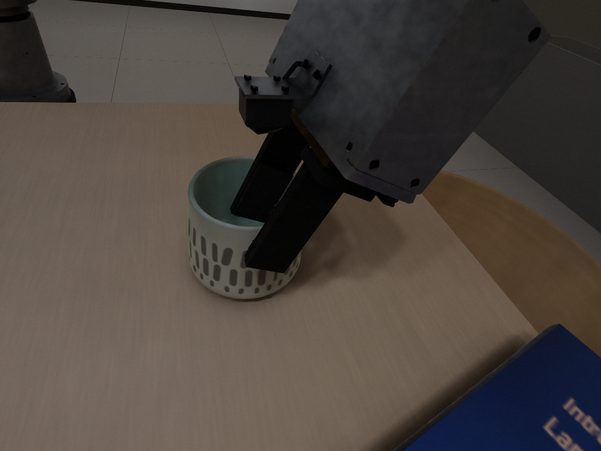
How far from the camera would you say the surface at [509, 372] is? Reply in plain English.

Its depth is about 0.235 m.

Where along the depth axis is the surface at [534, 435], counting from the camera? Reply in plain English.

Roughly 0.207 m.

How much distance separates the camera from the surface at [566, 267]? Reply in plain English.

The camera is 0.445 m from the surface at [566, 267].

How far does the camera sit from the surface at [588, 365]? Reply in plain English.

Close to 0.246 m.

